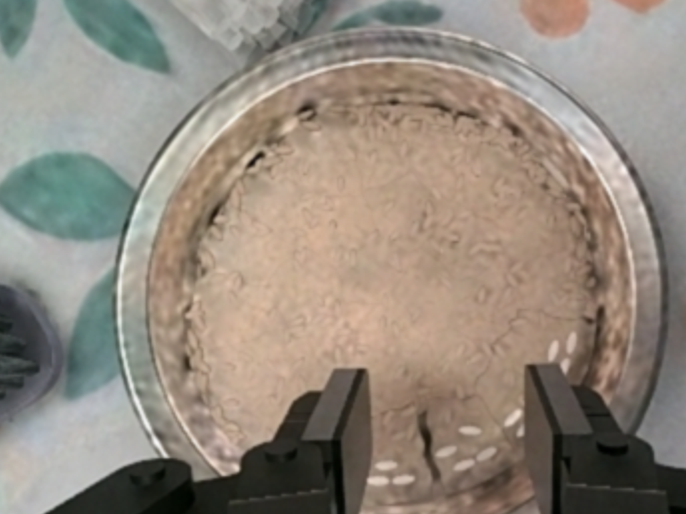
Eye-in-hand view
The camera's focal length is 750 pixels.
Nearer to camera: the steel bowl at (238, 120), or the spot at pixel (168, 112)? the steel bowl at (238, 120)
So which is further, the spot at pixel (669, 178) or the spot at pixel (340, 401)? the spot at pixel (669, 178)
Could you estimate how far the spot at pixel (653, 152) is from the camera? 21.4 cm
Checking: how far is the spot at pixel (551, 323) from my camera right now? 18.7 cm
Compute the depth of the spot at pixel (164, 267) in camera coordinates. 19.4 cm
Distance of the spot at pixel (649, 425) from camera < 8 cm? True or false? false
